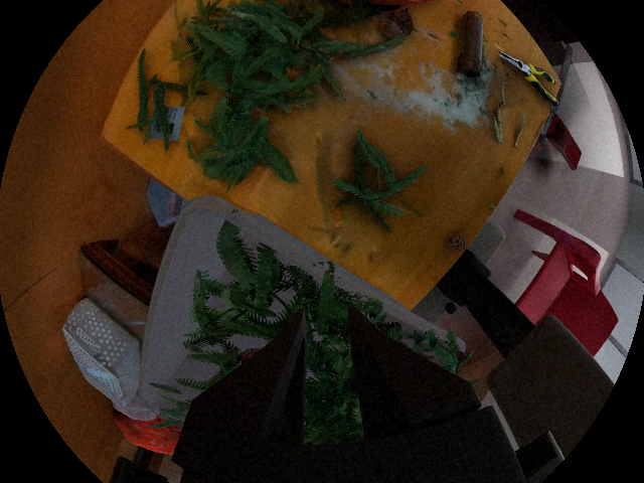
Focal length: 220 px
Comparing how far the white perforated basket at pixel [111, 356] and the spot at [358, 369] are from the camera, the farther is the white perforated basket at pixel [111, 356].
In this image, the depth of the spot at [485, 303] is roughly 452 millimetres.
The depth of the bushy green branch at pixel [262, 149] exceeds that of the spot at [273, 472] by 203 millimetres.
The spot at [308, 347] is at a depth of 141 millimetres.
